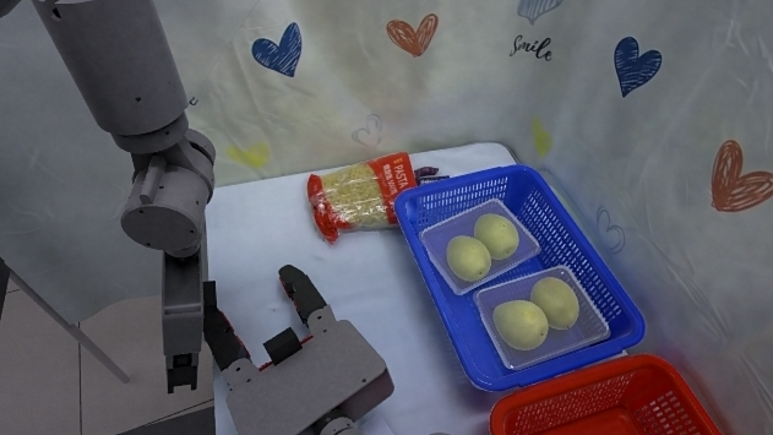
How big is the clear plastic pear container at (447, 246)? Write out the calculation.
Physical size: about 16.3 cm
Edge pixels: (435, 266), (520, 221)
Size in the image = sqrt((520 - 435)^2 + (266 - 221)^2) = 96 px
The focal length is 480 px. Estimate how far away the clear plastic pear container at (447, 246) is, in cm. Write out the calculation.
Depth = focal length * physical size / size in the image = 480 * 16.3 / 96 = 81.5 cm
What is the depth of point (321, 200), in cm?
88.2
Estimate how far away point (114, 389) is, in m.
1.43
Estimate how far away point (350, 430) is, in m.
0.50
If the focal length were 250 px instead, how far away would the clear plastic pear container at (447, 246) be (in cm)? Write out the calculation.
Depth = focal length * physical size / size in the image = 250 * 16.3 / 96 = 42.4 cm
